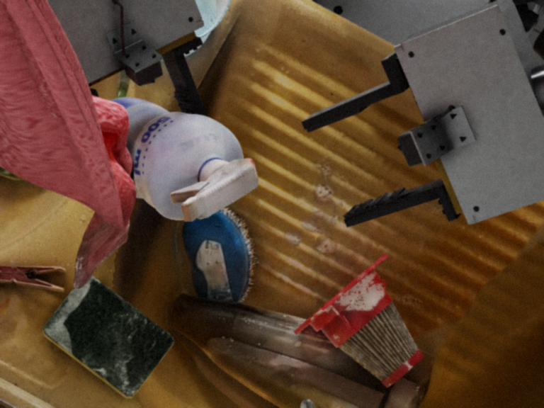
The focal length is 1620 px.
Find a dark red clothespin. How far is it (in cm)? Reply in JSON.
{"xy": [19, 271], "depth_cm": 145.4}
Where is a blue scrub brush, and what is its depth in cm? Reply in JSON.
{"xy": [217, 280], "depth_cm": 158.3}
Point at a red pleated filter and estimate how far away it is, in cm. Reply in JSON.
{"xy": [392, 349], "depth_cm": 152.6}
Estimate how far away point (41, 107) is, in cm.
100.0
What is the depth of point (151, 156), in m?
1.306
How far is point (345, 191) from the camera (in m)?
1.588
